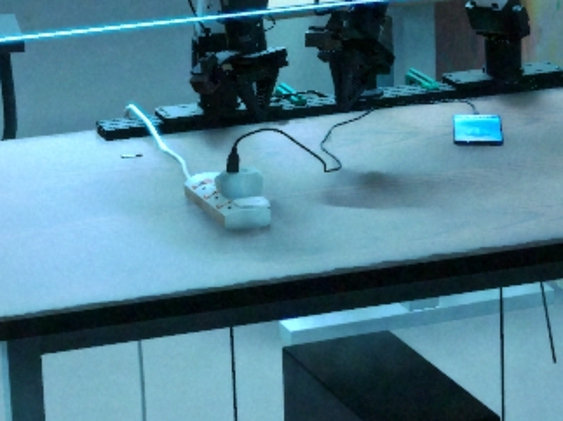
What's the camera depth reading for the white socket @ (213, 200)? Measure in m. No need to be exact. around 3.4 m
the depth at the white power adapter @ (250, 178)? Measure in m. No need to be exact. around 3.4 m
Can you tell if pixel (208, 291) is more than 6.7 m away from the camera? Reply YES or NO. NO
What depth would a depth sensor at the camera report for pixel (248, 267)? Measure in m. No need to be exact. around 3.1 m
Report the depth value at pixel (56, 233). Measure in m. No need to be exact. around 3.3 m
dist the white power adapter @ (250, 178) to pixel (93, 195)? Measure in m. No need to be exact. around 0.3 m
